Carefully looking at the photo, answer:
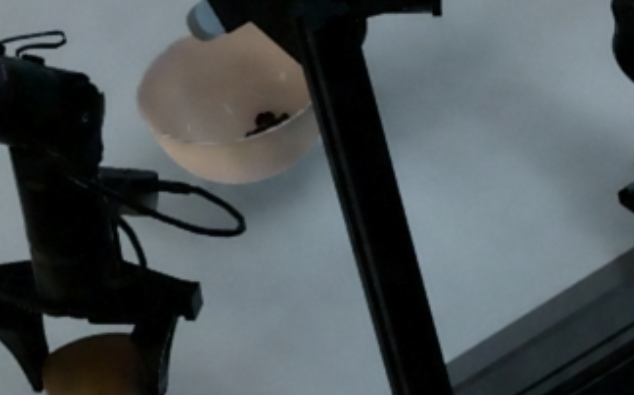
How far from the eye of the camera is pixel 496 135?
11.357ft

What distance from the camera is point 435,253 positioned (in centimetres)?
337.5

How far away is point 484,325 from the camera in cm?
330.5

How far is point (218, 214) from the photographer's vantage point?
11.354 feet

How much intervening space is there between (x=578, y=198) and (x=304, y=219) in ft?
0.67

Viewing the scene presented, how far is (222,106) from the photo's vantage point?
11.412ft

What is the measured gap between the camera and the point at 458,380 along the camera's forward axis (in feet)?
10.82

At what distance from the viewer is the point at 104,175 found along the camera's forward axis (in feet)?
10.42

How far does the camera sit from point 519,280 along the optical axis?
3.33m

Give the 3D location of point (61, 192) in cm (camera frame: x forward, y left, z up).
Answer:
(306.6, 16.8, 0.3)

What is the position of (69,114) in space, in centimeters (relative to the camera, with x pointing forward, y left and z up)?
(302.8, 16.1, 5.4)

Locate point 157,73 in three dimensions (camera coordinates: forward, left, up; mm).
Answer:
(3447, 118, 92)

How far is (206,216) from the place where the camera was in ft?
11.36
